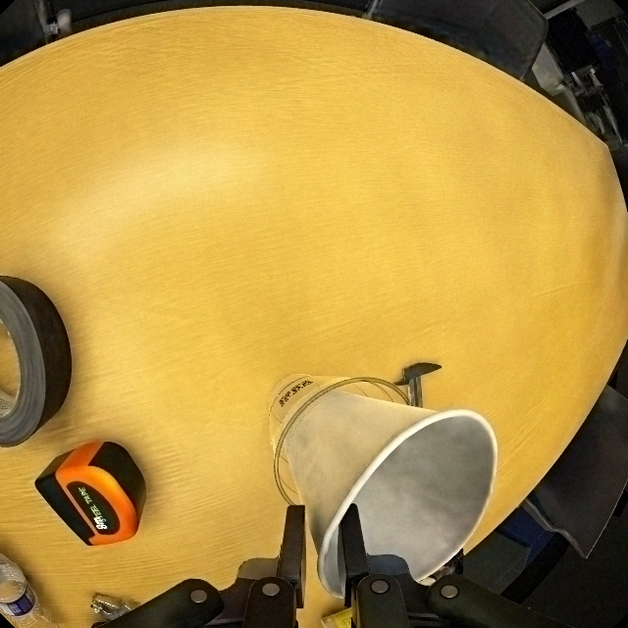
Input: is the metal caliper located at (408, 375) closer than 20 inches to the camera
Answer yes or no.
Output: yes
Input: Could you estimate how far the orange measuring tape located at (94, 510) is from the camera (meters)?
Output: 0.145 meters
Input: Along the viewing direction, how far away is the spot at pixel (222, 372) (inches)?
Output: 9.0 inches
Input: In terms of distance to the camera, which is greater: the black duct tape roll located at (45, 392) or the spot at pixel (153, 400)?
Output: the spot at pixel (153, 400)
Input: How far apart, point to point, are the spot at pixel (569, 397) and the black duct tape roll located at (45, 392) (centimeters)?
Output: 85.5 centimeters
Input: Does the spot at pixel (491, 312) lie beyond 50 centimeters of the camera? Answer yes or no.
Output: no
